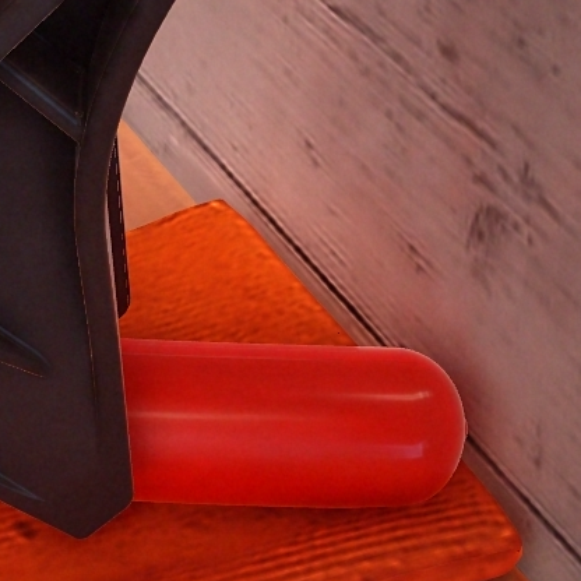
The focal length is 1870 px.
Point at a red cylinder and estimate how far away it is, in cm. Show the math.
Location: (390, 442)
Endpoints: (289, 506), (295, 345)
Size in the image = √((295 - 289)² + (506 - 345)²) = 161 px
Physical size ≈ 2.6 cm
Distance from the camera = focal length × physical size / size in the image = 1870 × 2.6 / 161 = 30.2 cm
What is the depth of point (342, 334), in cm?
33.5
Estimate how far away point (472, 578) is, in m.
0.303
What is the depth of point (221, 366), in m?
0.297
